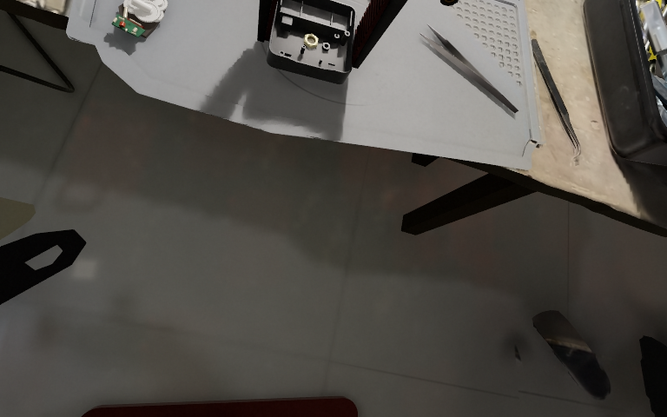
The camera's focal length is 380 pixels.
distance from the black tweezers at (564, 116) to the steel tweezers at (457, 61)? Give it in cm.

11.3 centimeters

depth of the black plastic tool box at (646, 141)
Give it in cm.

31.7 centimeters

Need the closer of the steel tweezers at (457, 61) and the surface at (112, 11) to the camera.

the surface at (112, 11)

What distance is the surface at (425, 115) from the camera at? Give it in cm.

29.6 centimeters

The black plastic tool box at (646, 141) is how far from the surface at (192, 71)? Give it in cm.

36.5 centimeters

